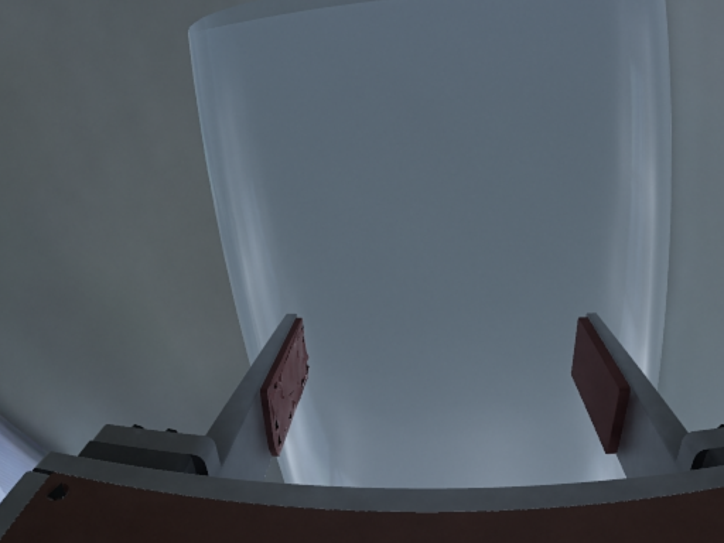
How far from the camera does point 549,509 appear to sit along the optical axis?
73mm

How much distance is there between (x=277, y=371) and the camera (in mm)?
140

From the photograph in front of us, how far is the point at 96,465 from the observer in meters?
0.086

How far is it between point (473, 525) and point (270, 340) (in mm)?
93

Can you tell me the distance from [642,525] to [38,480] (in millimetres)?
98

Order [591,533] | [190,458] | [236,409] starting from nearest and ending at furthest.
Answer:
[591,533] < [190,458] < [236,409]

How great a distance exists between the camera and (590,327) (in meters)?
0.152

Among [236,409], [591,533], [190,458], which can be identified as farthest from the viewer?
[236,409]

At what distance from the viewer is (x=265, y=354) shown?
5.75 inches

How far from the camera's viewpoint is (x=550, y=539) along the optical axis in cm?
6.8

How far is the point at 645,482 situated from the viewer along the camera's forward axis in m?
0.075

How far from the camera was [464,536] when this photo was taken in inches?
2.77

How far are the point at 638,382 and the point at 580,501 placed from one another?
0.059 m

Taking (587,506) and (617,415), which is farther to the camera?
(617,415)

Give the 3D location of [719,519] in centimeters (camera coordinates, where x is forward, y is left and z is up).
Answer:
(6.4, -5.2, -3.8)

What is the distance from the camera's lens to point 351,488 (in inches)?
3.21

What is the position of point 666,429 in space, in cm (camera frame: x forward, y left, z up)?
(10.2, -6.4, -3.5)

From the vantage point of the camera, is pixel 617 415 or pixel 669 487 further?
pixel 617 415

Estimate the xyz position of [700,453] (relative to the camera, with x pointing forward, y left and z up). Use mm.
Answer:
(84, -61, -35)

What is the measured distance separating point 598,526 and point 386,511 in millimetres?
31

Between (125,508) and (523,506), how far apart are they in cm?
6.2

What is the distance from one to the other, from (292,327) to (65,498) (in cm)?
9.3

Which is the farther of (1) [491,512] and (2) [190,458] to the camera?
(2) [190,458]
